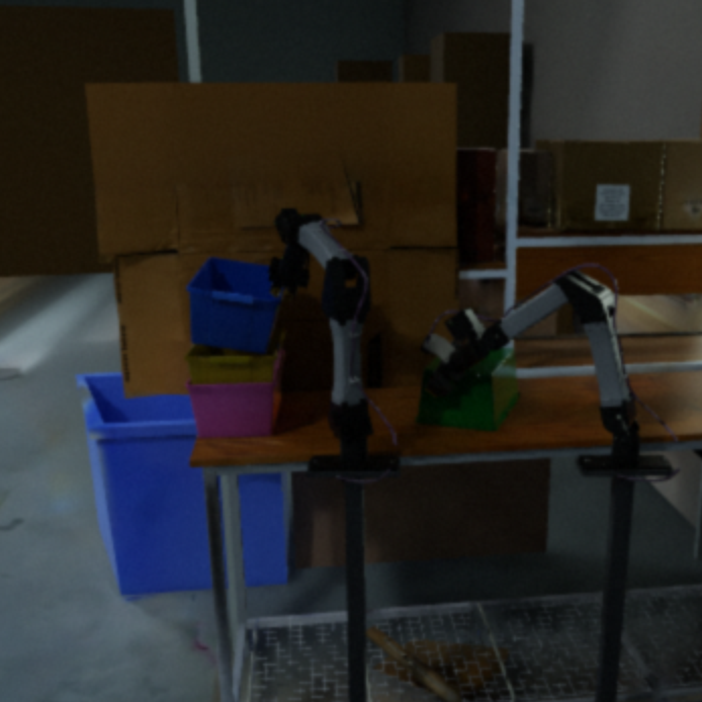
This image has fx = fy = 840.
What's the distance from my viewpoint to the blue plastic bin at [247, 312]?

2.04 metres

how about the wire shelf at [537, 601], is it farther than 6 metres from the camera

no

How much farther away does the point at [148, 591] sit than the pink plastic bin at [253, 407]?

1.04 metres

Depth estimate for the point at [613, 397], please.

1.84 metres

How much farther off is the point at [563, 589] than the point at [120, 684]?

0.41 metres

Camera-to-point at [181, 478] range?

2.99 metres

